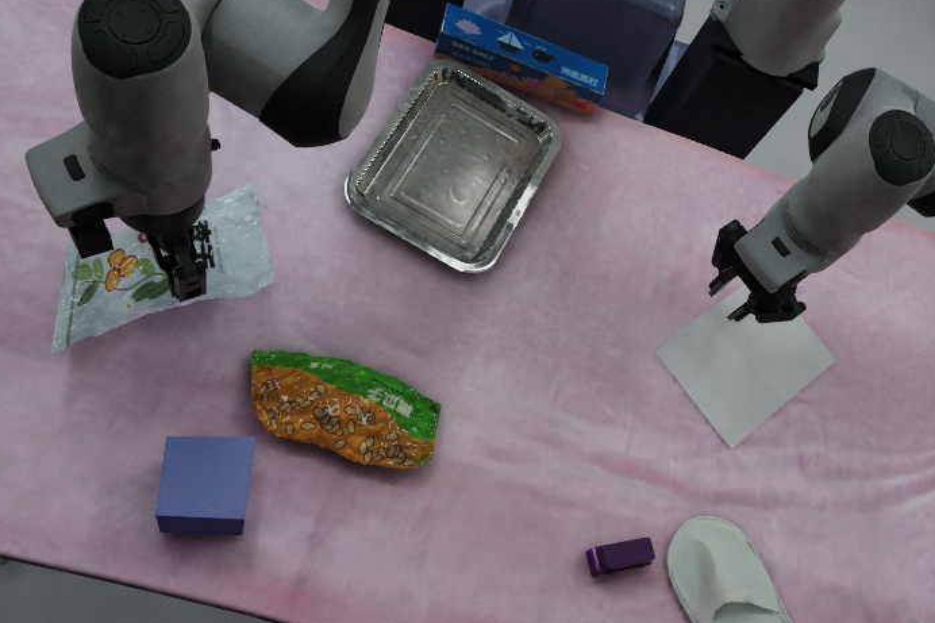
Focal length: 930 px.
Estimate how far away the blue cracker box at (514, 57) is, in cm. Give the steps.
Actual size ≈ 21.5 cm
Edges: (439, 28), (603, 92)
Size in pixels = √((603 - 439)² + (92 - 28)²) = 176 px
Distance = focal length × actual size / size in pixels = 930 × 21.5 / 176 = 113.6 cm
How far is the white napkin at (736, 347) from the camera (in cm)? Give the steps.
Actual size ≈ 14.9 cm
Edges: (707, 311), (783, 403)
Size in pixels = √((783 - 707)² + (403 - 311)²) = 119 px
Distance = focal length × actual size / size in pixels = 930 × 14.9 / 119 = 116.4 cm
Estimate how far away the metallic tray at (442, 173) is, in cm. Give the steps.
Actual size ≈ 19.1 cm
Edges: (385, 123), (526, 208)
Size in pixels = √((526 - 385)² + (208 - 123)²) = 165 px
Distance = focal length × actual size / size in pixels = 930 × 19.1 / 165 = 107.7 cm
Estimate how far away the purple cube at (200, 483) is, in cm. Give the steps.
Actual size ≈ 7.3 cm
Edges: (161, 481), (248, 486)
Size in pixels = √((248 - 161)² + (486 - 481)²) = 87 px
Distance = focal length × actual size / size in pixels = 930 × 7.3 / 87 = 78.0 cm
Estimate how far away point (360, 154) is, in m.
1.085
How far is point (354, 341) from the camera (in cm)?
100.3
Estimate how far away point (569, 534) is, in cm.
100.7
